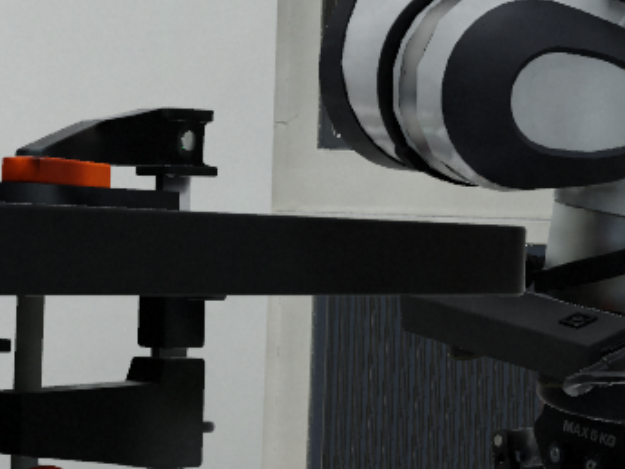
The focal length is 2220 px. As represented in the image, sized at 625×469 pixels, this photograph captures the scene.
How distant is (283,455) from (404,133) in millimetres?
584

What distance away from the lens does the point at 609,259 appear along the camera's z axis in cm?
104.3

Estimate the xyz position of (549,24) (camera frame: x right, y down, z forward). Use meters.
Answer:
(0.106, -0.095, 0.994)

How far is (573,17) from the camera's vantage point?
3.291 feet

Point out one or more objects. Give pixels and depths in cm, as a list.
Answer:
- clamp (169, 406): 92.2 cm

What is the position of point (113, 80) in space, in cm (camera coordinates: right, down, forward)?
(-17.8, -13.8, 202.0)

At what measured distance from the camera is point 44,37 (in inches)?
80.58

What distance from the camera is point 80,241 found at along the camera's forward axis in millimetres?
624

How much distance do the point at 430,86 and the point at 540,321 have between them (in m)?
0.118

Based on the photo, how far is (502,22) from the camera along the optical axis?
3.256ft

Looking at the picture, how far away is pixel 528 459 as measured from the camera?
1131 mm

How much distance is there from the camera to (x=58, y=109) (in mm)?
2040

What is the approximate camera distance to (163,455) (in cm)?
92.1
